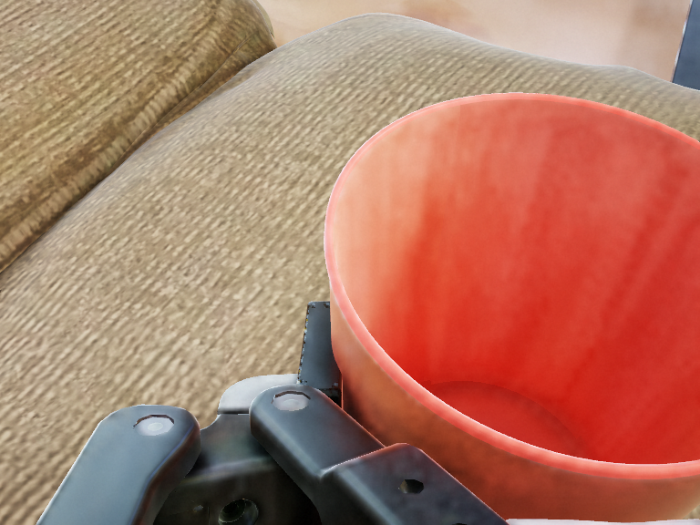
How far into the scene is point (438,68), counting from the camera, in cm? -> Looks like 30 cm.
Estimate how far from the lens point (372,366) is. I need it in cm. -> Its depth is about 11 cm.
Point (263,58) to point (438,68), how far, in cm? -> My estimate is 9 cm.
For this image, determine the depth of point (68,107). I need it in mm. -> About 300 mm from the camera.
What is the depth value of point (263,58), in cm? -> It's about 36 cm away.
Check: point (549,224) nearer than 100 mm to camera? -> Nope.
